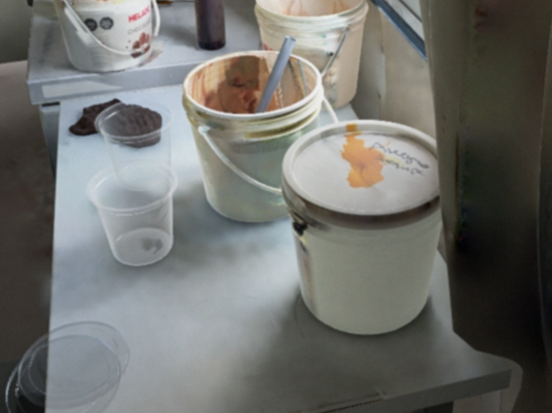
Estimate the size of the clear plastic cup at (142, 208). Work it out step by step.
True size ≈ 14.4 cm
Opposite edges: (120, 161), (164, 255)
Apparent size = sqrt((164 - 120)^2 + (255 - 161)^2) = 104 px
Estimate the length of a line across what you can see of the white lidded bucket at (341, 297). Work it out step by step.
True size ≈ 16.3 cm
Opposite edges: (295, 255), (430, 275)
Apparent size = sqrt((430 - 295)^2 + (275 - 255)^2) = 136 px
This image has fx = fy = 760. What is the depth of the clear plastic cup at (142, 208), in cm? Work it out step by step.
Depth = focal length * true size / apparent size = 760 * 14.4 / 104 = 105.2 cm
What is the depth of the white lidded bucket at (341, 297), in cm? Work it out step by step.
Depth = focal length * true size / apparent size = 760 * 16.3 / 136 = 91.1 cm
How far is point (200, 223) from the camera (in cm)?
110.6
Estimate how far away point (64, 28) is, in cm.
145.0
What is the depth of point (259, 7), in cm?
130.4
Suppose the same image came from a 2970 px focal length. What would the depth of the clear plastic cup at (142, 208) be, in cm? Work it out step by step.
Depth = focal length * true size / apparent size = 2970 * 14.4 / 104 = 411.2 cm
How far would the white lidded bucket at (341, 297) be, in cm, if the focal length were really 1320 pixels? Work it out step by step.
Depth = focal length * true size / apparent size = 1320 * 16.3 / 136 = 158.2 cm
